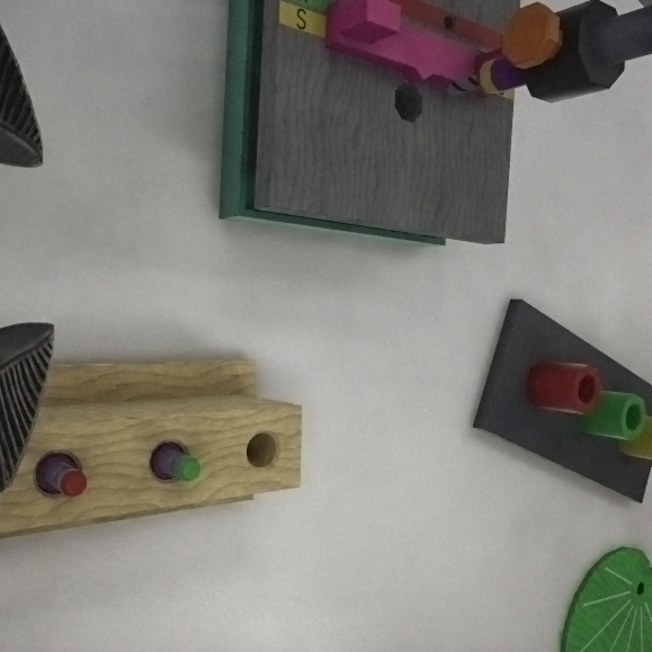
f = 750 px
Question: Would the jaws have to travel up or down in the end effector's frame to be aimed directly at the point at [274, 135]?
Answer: up

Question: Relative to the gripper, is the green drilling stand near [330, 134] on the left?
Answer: no

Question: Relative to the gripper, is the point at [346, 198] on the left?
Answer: no

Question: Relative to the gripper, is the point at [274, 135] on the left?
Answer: no

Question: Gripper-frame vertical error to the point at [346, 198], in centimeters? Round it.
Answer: up: 2 cm

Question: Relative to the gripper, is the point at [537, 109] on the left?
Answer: no

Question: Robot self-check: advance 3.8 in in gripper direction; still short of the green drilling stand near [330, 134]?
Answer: yes

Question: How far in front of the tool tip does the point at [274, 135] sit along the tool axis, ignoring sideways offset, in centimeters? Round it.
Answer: approx. 16 cm

